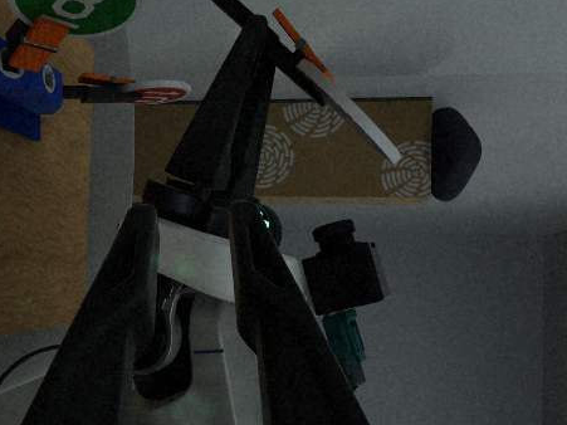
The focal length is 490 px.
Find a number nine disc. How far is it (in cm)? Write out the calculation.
Position in the image: (351, 110)
Endpoints: (300, 62), (398, 160)
Size in pixels = sqrt((398 - 300)^2 + (160 - 62)^2) = 139 px
Real size ≈ 5.9 cm
Distance from the camera = focal length * real size / size in pixels = 490 * 5.9 / 139 = 20.8 cm
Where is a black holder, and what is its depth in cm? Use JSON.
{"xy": [286, 62], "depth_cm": 22.4}
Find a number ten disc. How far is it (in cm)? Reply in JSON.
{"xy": [177, 91], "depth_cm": 38.4}
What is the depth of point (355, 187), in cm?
130.0
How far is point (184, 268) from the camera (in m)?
0.20
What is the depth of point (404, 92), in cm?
126.6
